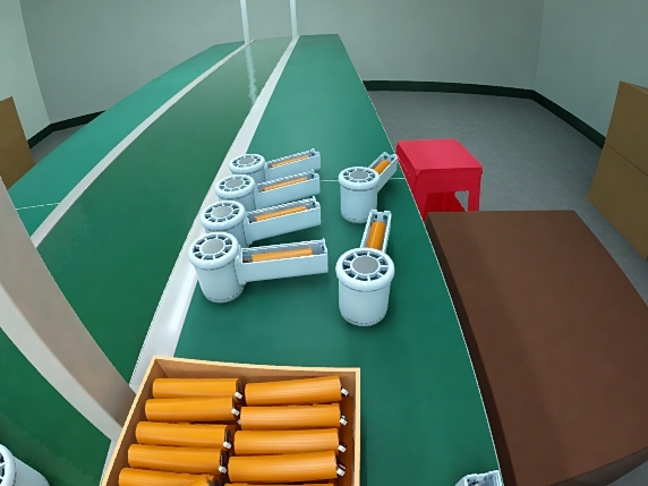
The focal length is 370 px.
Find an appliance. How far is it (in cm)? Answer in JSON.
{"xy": [215, 254], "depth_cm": 36.8}
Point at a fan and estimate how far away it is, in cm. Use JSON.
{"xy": [9, 485], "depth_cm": 16.4}
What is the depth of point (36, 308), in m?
0.163
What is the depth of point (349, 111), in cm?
89.9
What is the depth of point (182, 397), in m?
0.235
